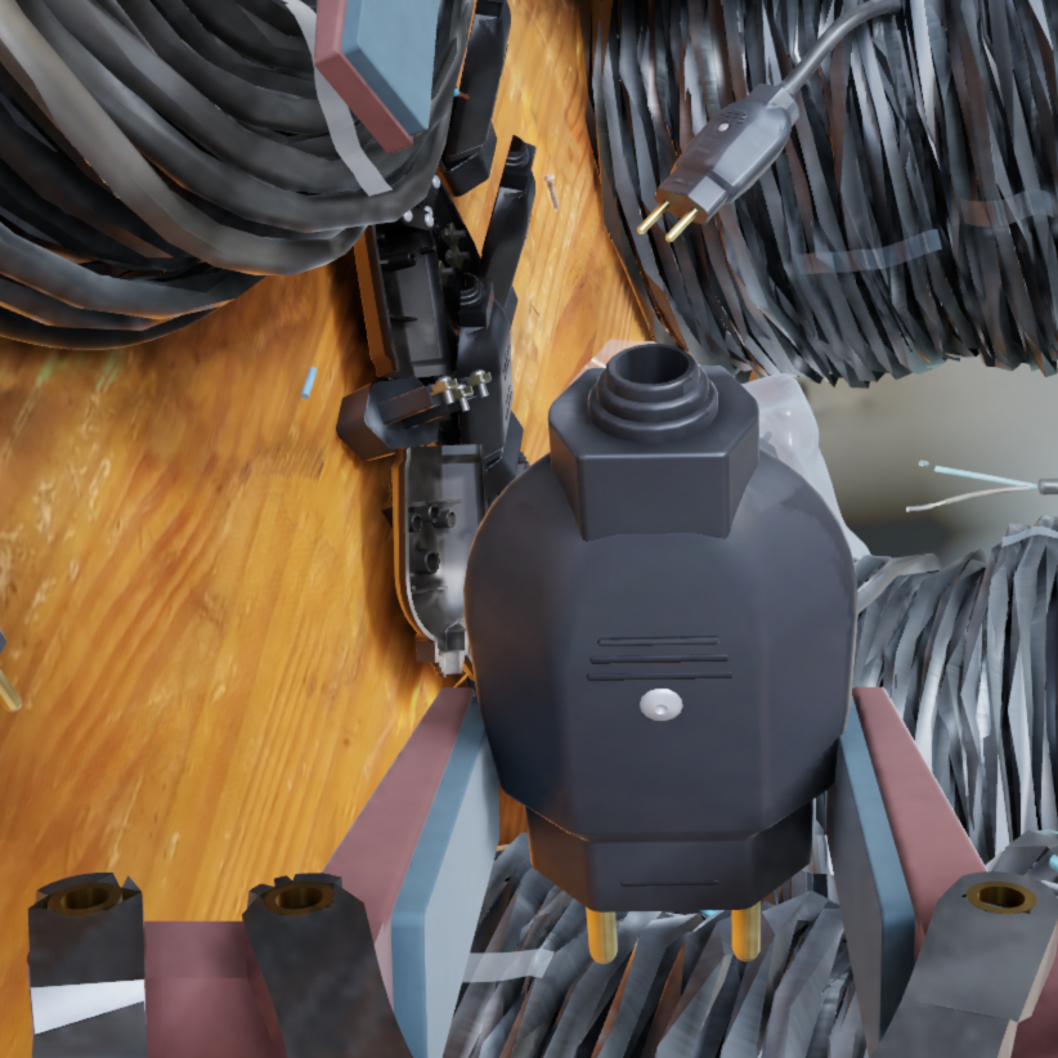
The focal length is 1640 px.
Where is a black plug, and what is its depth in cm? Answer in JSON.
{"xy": [680, 574], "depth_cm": 17.2}
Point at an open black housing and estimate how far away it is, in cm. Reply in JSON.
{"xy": [434, 587], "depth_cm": 53.8}
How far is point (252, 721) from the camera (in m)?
0.46
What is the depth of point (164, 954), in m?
0.14
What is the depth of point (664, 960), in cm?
43.1
